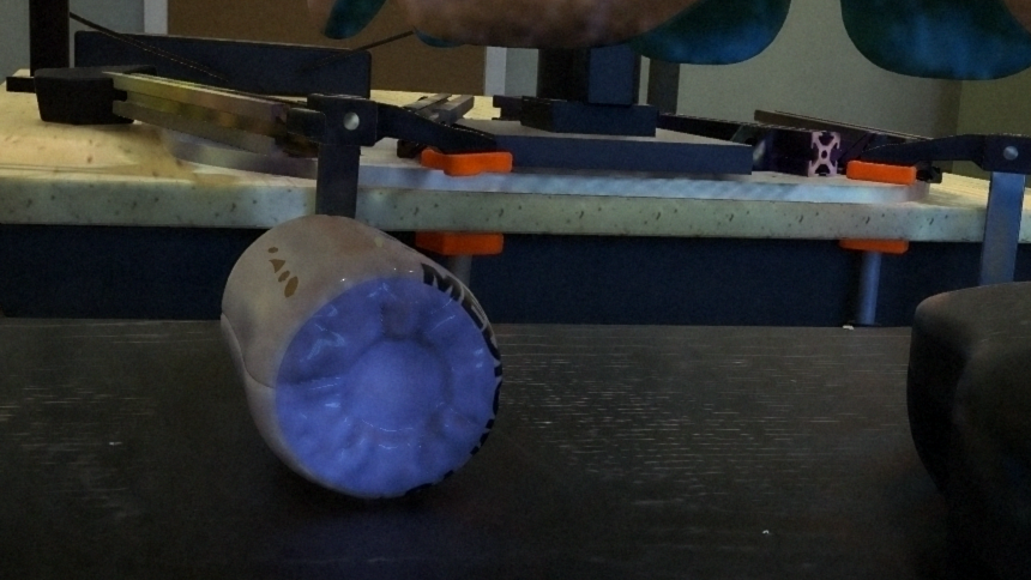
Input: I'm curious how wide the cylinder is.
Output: 50 mm
